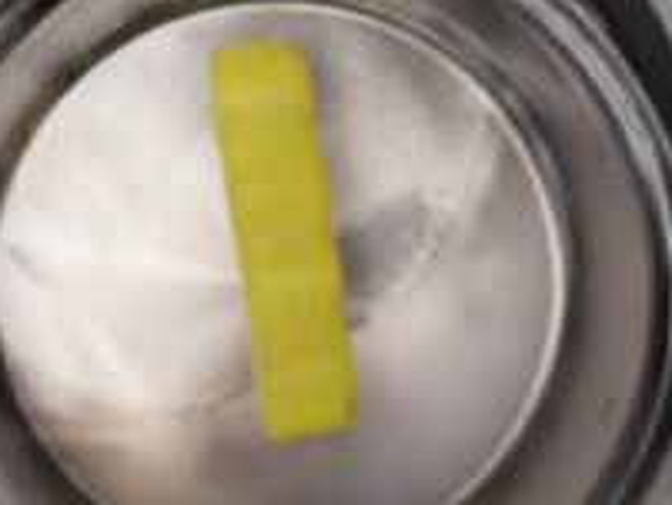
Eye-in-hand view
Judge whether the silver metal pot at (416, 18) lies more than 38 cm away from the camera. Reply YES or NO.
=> NO
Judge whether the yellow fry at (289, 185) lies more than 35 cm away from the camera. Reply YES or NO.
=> NO
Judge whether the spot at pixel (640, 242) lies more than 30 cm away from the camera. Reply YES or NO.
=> NO
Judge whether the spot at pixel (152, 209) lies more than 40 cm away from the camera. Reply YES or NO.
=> NO
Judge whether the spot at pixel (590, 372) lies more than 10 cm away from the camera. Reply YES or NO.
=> YES
